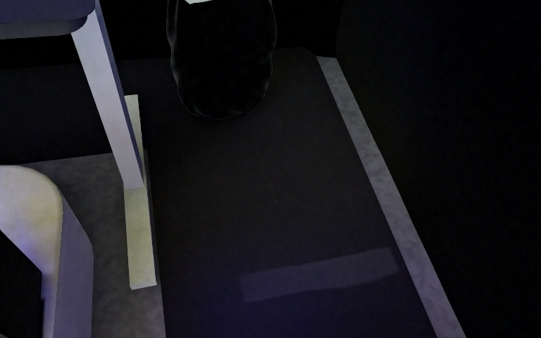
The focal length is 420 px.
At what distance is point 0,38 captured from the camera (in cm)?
43.6

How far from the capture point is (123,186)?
1.175 meters

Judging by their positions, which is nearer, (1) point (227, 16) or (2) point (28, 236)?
(2) point (28, 236)

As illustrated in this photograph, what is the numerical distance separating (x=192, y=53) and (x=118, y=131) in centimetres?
29.4

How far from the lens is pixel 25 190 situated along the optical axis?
2.759 feet

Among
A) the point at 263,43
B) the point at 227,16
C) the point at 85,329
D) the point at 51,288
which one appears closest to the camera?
the point at 51,288

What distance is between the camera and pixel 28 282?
683 millimetres

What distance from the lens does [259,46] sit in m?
1.116

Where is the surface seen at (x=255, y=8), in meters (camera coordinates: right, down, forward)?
(-0.038, -0.403, 1.048)

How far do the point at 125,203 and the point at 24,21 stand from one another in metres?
0.780

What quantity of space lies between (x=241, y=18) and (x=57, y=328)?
79.3 centimetres

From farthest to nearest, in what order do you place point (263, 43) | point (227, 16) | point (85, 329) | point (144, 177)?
point (144, 177), point (263, 43), point (227, 16), point (85, 329)

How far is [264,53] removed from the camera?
1151 millimetres

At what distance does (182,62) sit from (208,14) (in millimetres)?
173

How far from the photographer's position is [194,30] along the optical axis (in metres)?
1.050

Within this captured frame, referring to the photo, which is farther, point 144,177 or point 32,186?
point 144,177

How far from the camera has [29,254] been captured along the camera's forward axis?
2.525 feet

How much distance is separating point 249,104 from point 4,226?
2.436ft

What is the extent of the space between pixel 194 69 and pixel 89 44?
393mm

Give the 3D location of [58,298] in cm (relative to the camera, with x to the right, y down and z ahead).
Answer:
(-37.9, 23.1, 74.3)

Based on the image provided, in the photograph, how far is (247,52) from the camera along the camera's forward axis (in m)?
1.117

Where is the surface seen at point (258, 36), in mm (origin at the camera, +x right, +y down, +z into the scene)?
(-32, -348, 1091)

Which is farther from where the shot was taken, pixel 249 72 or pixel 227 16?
pixel 249 72
